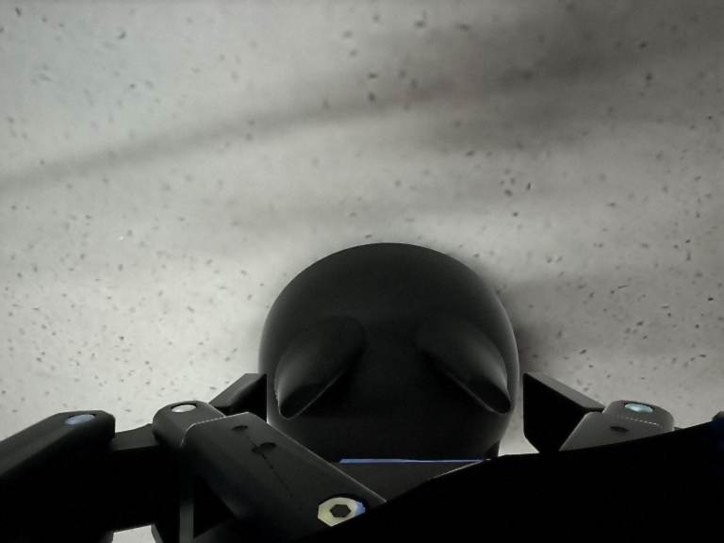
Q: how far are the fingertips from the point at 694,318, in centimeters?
15 cm
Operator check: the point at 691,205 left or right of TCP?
right
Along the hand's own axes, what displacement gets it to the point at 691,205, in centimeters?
13 cm right / 7 cm up / 2 cm forward
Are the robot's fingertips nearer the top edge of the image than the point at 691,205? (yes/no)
no
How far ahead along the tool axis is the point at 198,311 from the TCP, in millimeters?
41 mm
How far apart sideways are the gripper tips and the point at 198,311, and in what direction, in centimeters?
9 cm left
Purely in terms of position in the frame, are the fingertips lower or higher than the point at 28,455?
higher
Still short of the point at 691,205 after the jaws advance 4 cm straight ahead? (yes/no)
no
